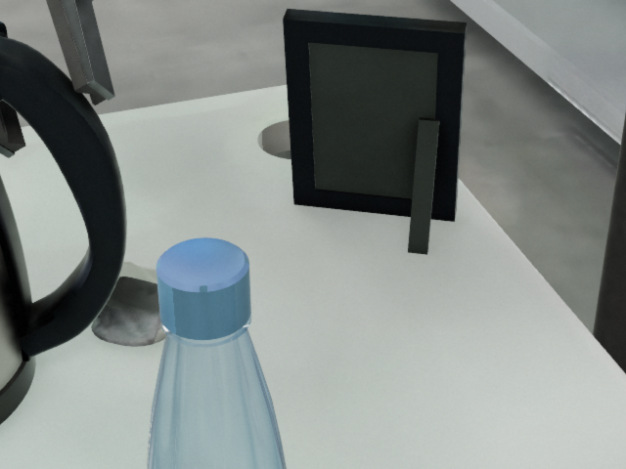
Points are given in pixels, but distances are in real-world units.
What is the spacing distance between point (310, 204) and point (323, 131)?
66mm

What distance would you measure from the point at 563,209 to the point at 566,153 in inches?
8.16

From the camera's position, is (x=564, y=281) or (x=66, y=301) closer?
(x=66, y=301)

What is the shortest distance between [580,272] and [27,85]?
165.1 cm

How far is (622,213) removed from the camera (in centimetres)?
97.6

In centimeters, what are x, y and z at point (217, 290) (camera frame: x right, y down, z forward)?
(-3.1, 1.8, 40.4)

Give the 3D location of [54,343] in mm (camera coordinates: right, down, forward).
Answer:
(-143, 60, 692)

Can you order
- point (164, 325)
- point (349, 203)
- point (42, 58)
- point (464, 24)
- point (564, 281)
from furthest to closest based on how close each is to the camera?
point (564, 281), point (349, 203), point (464, 24), point (42, 58), point (164, 325)

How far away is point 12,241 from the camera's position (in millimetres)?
662

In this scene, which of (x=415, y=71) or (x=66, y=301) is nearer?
(x=66, y=301)

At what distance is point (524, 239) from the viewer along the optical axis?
222.2 cm

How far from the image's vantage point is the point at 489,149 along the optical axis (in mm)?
2491

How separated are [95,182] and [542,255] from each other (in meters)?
1.623

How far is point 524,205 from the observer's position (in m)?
2.316

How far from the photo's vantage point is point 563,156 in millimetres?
2464

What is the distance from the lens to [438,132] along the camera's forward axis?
0.809 m

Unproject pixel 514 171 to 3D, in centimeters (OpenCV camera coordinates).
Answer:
(38.6, -12.1, 241.8)

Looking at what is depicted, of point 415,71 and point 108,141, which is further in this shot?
point 415,71

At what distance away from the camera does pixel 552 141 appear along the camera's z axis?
99.04 inches

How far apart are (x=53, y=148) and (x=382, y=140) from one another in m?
0.264

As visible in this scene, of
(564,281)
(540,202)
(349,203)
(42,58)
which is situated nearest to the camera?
(42,58)

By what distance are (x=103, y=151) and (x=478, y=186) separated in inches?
70.46

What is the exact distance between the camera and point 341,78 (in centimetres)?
79.7
